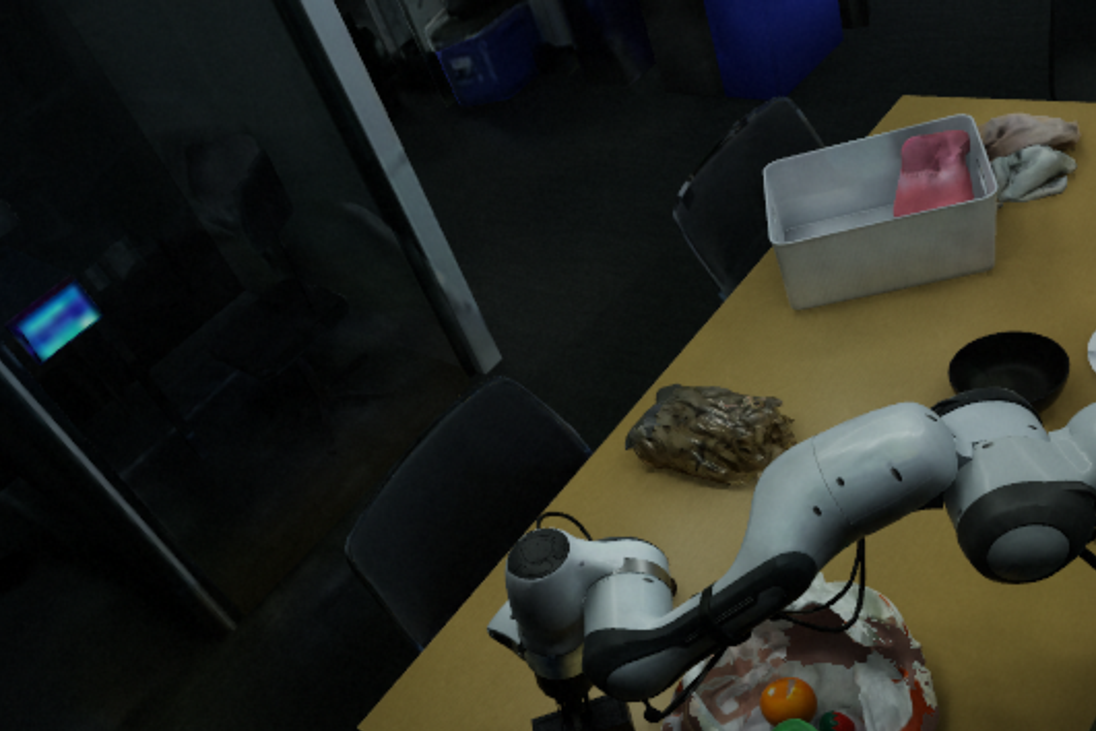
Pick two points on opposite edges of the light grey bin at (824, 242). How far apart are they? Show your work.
Physical size ~ 40.4 cm
Edge pixels: (772, 243), (998, 186)
Size in the image = sqrt((998 - 772)**2 + (243 - 186)**2) = 233 px
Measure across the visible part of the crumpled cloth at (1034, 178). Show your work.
Physical size ~ 9.7 cm
Edge pixels: (1027, 149), (1040, 198)
Size in the image = sqrt((1040 - 1027)**2 + (198 - 149)**2) = 51 px
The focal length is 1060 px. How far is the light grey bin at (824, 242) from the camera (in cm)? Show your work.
Depth = focal length * physical size / size in the image = 1060 * 40.4 / 233 = 183.8 cm
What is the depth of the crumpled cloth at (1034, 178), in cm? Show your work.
Depth = focal length * physical size / size in the image = 1060 * 9.7 / 51 = 201.6 cm
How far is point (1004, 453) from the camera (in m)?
0.962
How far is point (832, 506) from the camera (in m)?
0.986
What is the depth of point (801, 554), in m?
0.997
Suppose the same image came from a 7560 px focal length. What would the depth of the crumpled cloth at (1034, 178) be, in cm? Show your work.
Depth = focal length * physical size / size in the image = 7560 * 9.7 / 51 = 1437.9 cm
